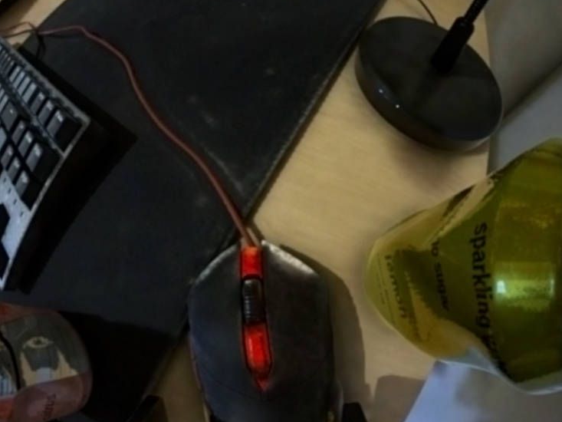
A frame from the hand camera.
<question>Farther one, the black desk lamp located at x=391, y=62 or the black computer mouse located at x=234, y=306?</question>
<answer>the black desk lamp</answer>
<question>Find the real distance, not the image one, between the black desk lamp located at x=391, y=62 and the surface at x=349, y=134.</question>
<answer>5.7 cm</answer>
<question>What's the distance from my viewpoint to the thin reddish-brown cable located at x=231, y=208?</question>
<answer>14.0 cm</answer>
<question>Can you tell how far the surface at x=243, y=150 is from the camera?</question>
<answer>15.1 cm</answer>
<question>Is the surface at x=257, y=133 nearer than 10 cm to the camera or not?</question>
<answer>no</answer>
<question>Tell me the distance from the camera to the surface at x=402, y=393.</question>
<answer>12.1 cm</answer>
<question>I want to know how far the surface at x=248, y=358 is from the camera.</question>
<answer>9.8 cm</answer>
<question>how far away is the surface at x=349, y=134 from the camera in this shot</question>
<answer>16.0 cm</answer>
